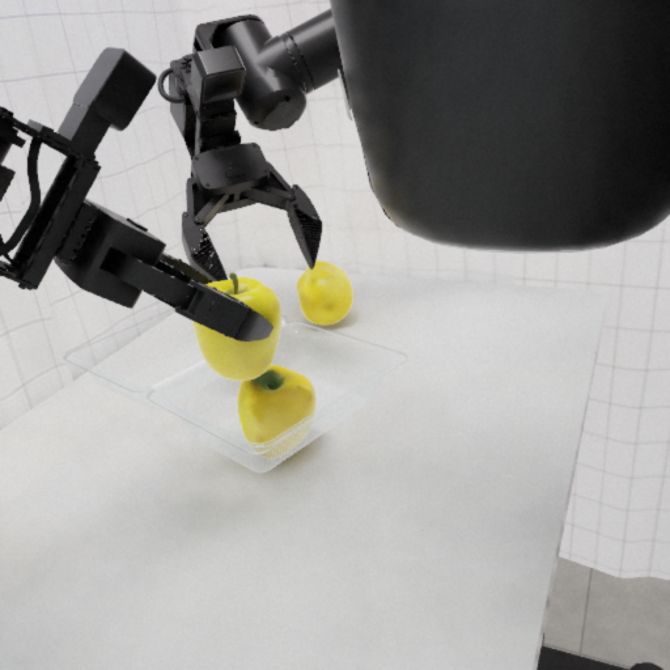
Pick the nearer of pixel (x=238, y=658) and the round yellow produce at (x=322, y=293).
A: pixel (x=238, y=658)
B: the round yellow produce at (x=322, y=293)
A: pixel (x=238, y=658)
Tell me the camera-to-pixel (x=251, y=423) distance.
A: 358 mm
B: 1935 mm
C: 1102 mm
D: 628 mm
D: 628 mm
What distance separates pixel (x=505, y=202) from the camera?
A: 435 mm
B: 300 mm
B: 300 mm
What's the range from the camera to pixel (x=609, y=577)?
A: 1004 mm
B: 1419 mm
B: 1419 mm
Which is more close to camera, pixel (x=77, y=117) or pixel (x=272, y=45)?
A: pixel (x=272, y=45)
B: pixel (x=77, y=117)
B: pixel (x=77, y=117)
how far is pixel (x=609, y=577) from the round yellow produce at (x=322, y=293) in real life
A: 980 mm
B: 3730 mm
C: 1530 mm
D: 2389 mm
A: 980 mm
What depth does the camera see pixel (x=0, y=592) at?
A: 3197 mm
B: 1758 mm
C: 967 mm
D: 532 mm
D: 532 mm
